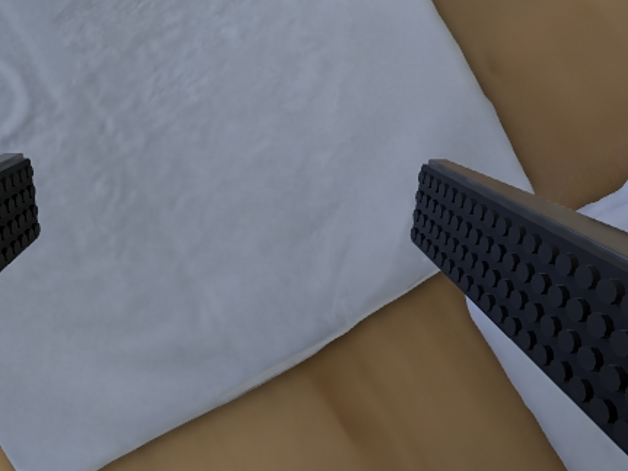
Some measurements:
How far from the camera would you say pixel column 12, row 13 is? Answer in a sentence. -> The depth of pixel column 12, row 13 is 10.6 in.
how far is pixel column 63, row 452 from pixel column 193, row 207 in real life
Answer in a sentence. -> distance from pixel column 193, row 207 to pixel column 63, row 452 is roughly 6.6 in
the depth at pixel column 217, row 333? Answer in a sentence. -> The depth of pixel column 217, row 333 is 10.8 in.
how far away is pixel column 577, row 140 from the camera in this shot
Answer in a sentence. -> The depth of pixel column 577, row 140 is 11.9 in.
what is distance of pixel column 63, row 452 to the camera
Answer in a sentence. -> Relative to the camera, pixel column 63, row 452 sits at a depth of 10.6 in.
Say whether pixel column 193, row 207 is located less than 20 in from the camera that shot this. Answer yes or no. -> Yes
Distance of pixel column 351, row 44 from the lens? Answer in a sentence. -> The depth at pixel column 351, row 44 is 11.1 in.
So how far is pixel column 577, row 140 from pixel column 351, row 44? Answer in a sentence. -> distance from pixel column 577, row 140 to pixel column 351, row 44 is roughly 5.6 in
